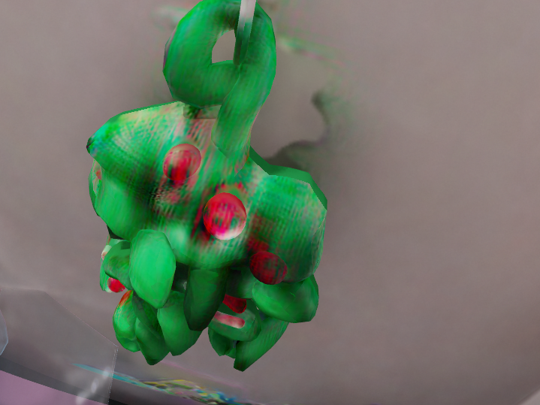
**Compute the norm of the vector from the point at <176, 29> to the green hanging ornament at pixel <185, 155>.**
3.3 cm.

**What distance separates the green hanging ornament at pixel <185, 155> from the camera?**
11.6 cm.

**What's the depth to the point at <176, 29>?**
11.1 cm.

**Give an estimate of the distance between the point at <254, 262> and the point at <170, 218>.**
2.5 cm.

**Could you estimate how far the point at <170, 218> is from the camera?**
11.9 cm.

**How far does the camera sit from the point at <227, 97>?**
11.7 cm.

**Can you tell how far the point at <123, 281> is from the camera?**
14.7 cm.

